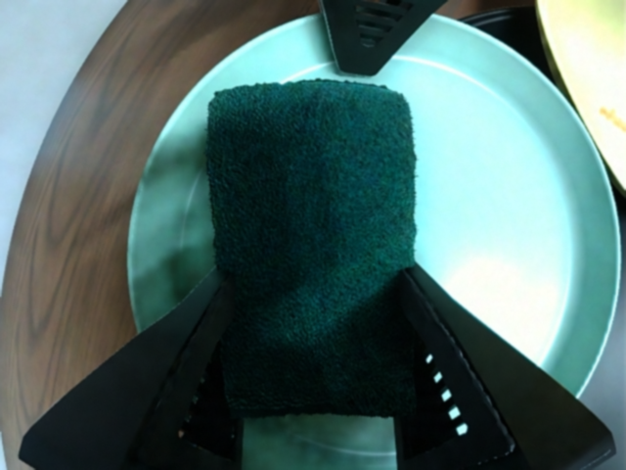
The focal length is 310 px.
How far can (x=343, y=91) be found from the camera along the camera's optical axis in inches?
2.99

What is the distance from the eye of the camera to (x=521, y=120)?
0.339ft

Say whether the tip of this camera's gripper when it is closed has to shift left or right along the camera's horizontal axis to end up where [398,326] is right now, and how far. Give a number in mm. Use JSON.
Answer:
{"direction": "right", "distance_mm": 21}

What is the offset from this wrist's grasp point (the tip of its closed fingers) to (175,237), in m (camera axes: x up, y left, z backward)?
(0.007, 0.052, -0.009)

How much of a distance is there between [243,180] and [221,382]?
5.6 cm

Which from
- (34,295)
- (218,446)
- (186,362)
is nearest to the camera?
(186,362)

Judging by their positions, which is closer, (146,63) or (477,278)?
(477,278)

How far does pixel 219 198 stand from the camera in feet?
0.238

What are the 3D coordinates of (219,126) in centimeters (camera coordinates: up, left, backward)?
(2.8, 2.4, -7.3)

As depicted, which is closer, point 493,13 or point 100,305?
point 493,13

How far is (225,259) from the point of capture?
0.073 meters

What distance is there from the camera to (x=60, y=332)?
171mm

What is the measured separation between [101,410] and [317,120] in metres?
0.076

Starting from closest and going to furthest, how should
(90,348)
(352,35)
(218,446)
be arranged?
(218,446) → (352,35) → (90,348)

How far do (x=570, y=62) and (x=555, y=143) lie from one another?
5.3 cm

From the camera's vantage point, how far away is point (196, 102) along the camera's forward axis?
0.094 m

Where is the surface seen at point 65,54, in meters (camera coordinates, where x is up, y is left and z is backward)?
(0.182, 0.251, -0.200)

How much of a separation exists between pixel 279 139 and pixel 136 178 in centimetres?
13.9

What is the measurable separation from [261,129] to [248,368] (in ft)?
0.200

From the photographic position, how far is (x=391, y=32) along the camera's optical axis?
3.47 inches

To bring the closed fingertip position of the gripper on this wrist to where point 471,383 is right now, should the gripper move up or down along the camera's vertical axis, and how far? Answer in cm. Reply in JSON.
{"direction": "down", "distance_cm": 1.6}

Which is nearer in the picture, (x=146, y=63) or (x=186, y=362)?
(x=186, y=362)

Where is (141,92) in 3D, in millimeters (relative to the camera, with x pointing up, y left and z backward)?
(103, 125, -182)

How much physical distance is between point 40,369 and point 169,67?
0.899 feet

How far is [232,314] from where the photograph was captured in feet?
0.235

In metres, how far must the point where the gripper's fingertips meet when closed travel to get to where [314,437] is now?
0.069

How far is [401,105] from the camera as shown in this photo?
0.260ft
